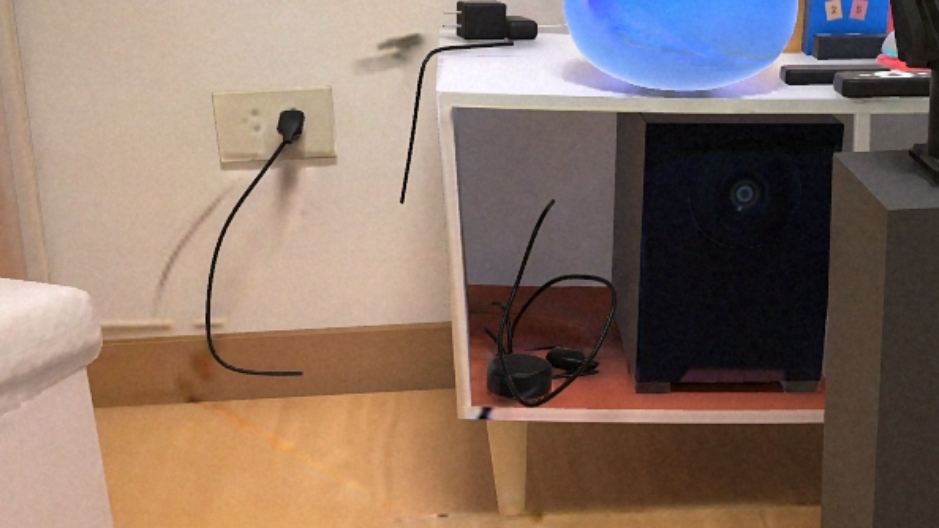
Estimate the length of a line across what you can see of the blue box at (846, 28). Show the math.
Actual span: about 7.1 cm
Endpoints: (803, 28), (886, 29)
Apparent span = sqrt((886 - 803)^2 + (29 - 28)^2) = 83 px
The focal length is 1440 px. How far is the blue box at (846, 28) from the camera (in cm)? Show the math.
Depth = focal length * actual span / apparent span = 1440 * 7.1 / 83 = 123.2 cm
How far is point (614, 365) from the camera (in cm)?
123.0
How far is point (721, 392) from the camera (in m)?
1.18
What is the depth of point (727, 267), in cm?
113.4
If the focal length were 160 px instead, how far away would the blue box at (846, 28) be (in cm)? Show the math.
Depth = focal length * actual span / apparent span = 160 * 7.1 / 83 = 13.7 cm
